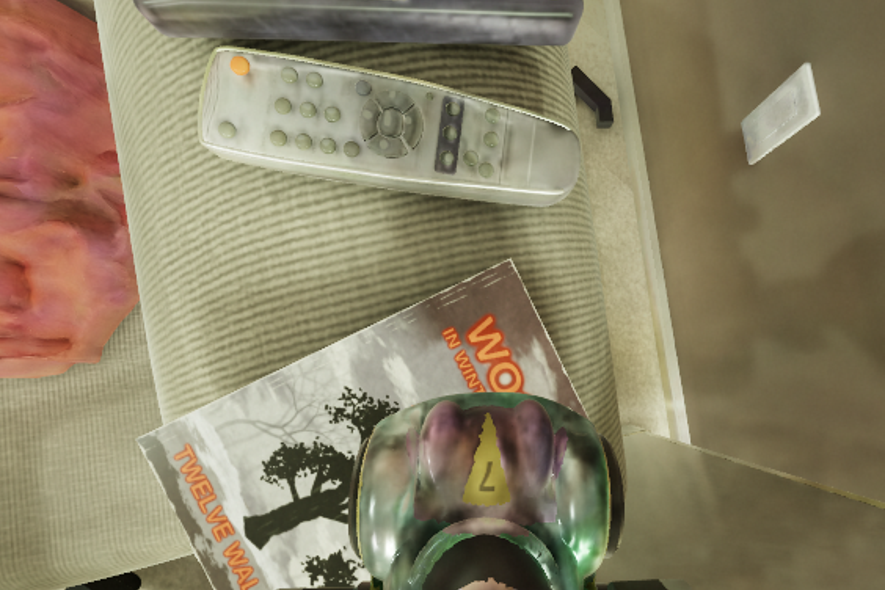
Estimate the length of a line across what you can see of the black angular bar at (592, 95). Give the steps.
True size: about 16.1 cm
Opposite edges: (574, 66), (611, 127)
Apparent size = sqrt((611 - 574)^2 + (127 - 66)^2) = 71 px
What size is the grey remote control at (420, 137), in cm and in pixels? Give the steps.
True size: about 16.8 cm
Opposite edges: (199, 96), (580, 168)
Apparent size = sqrt((580 - 199)^2 + (168 - 96)^2) = 388 px
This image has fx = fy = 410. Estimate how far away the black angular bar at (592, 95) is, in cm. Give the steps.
Depth = focal length * true size / apparent size = 410 * 16.1 / 71 = 93.0 cm
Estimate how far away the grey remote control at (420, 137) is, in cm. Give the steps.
Depth = focal length * true size / apparent size = 410 * 16.8 / 388 = 17.8 cm
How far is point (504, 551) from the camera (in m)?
0.074
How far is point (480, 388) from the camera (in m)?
0.174
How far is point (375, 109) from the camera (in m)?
0.177
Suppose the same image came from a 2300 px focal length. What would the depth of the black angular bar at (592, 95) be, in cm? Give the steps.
Depth = focal length * true size / apparent size = 2300 * 16.1 / 71 = 521.5 cm
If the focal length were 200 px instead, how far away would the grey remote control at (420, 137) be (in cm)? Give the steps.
Depth = focal length * true size / apparent size = 200 * 16.8 / 388 = 8.7 cm
